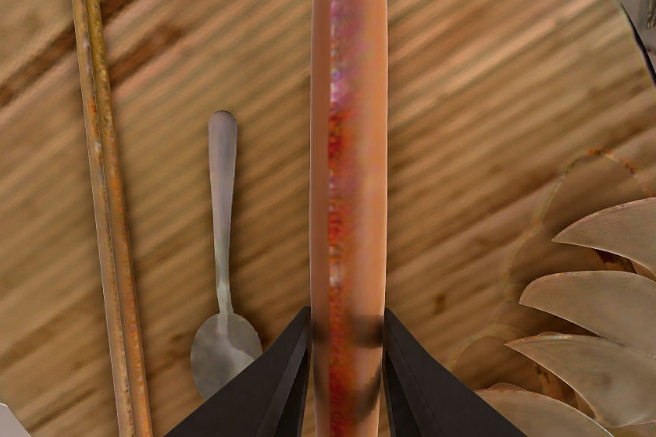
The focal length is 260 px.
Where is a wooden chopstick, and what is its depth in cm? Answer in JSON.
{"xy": [105, 89], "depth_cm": 11.3}
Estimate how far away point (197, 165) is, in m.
0.12
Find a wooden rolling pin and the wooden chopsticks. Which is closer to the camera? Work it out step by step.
Wooden rolling pin: at (363, 5), depth ~ 7.4 cm
Wooden chopsticks: at (121, 370), depth ~ 12.6 cm
Depths: 7.4 < 12.6
Closer: wooden rolling pin
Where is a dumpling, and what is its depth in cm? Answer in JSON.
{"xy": [653, 239], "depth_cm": 9.1}
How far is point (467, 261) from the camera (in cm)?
11.7
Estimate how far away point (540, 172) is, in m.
0.11
